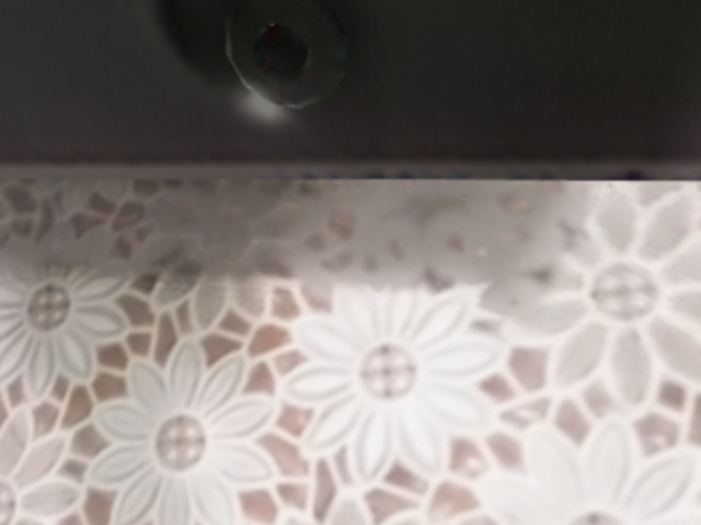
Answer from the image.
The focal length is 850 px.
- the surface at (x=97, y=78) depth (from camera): 3.7 centimetres
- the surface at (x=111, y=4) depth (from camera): 3.5 centimetres
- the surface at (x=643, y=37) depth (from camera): 3.1 centimetres
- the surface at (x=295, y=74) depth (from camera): 3.4 centimetres
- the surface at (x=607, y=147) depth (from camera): 3.4 centimetres
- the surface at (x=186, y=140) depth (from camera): 3.8 centimetres
